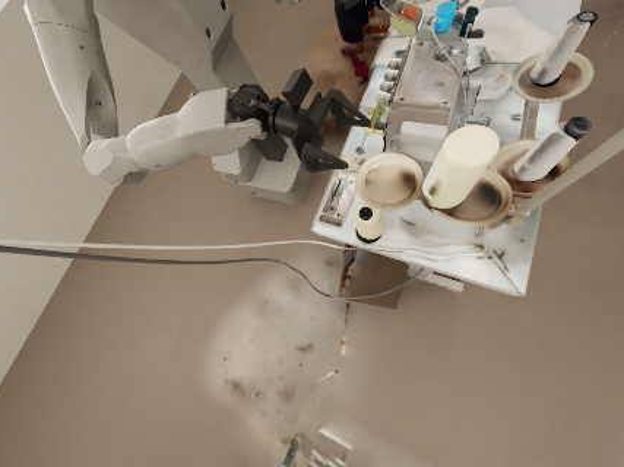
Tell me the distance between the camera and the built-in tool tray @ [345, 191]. 717 mm
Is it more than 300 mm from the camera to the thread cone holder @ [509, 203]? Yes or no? yes
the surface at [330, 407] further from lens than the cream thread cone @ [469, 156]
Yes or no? yes
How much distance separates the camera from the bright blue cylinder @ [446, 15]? 451 mm
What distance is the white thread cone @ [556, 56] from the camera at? 409 mm
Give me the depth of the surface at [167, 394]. 1494 mm
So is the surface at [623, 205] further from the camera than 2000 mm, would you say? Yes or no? no
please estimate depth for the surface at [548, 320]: 1055 mm
